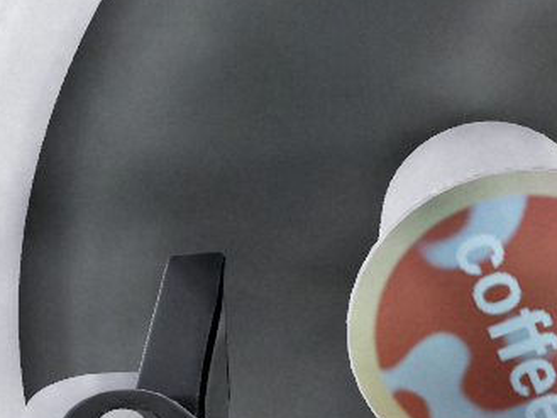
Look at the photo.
Is the camera closer to the spot at x=364, y=359 than to the spot at x=31, y=415? Answer in JSON. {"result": false}
I'm trying to tell which is farther from the camera, the spot at x=273, y=26 or the spot at x=530, y=253. Answer in JSON. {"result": "spot at x=273, y=26"}
Depth difference? the spot at x=187, y=183 vs. the small white cup near x=493, y=373. Answer in centimetres. Answer in JSON. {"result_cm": 3.8}
What's the distance from my viewpoint to the spot at x=170, y=21 in centimetres? Answer in JSON. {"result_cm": 21.1}
More than 24 centimeters between the camera and the spot at x=530, y=227? Answer in JSON. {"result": false}
